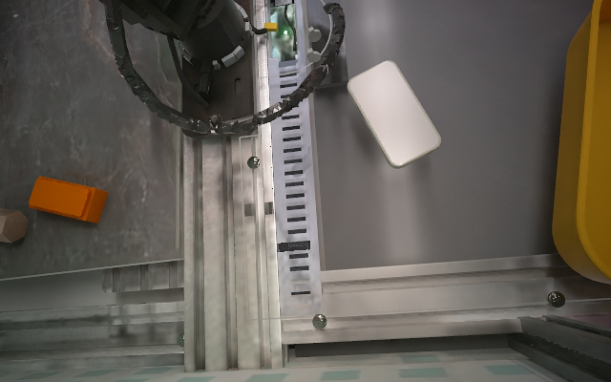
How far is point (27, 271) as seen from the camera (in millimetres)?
406

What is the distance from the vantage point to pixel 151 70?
430 mm

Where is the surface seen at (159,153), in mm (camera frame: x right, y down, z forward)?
(-144, -37, 409)

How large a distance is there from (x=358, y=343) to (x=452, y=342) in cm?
8.5

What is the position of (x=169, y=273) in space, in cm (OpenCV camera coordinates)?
(-13.3, 8.0, 40.4)

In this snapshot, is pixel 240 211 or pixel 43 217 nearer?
pixel 240 211

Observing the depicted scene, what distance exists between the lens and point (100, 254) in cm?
39.7

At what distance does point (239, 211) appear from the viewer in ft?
1.272

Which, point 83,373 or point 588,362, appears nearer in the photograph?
point 588,362

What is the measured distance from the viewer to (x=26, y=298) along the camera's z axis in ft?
1.601

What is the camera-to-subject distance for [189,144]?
41.0cm

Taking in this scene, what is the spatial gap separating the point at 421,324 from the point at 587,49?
0.246 meters

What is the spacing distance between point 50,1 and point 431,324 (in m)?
0.526

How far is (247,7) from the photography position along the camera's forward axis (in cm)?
40.7

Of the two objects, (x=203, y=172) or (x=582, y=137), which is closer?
(x=582, y=137)

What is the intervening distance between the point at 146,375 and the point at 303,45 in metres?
0.339

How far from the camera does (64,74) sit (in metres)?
0.446
